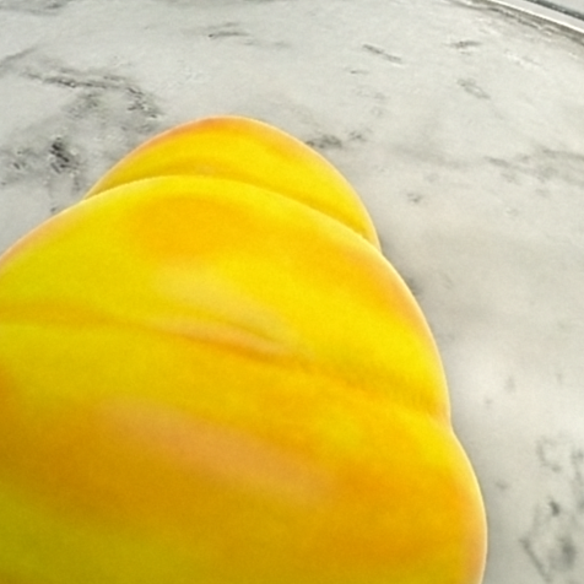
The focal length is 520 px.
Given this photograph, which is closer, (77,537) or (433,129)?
(77,537)

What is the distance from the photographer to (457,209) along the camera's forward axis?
0.099 m

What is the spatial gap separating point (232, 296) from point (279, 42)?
10.8 cm

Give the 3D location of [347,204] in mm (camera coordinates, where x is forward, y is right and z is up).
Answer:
(74, 8, 13)

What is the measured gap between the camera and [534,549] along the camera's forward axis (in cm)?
6.4

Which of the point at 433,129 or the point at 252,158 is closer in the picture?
the point at 252,158

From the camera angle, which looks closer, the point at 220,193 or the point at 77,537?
the point at 77,537

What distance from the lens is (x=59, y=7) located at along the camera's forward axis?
149 millimetres

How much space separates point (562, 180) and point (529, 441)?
0.063m

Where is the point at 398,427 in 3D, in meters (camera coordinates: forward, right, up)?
(0.047, 0.010, -0.013)

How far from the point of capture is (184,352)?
4.5 cm

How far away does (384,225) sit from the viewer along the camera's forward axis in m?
0.097

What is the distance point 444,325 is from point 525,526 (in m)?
0.036

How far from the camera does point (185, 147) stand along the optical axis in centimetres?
6.8

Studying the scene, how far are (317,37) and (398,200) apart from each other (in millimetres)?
65

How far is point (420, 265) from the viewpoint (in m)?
0.091

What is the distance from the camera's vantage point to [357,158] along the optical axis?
0.106 meters

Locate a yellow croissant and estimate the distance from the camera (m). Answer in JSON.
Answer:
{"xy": [102, 534], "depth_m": 0.035}
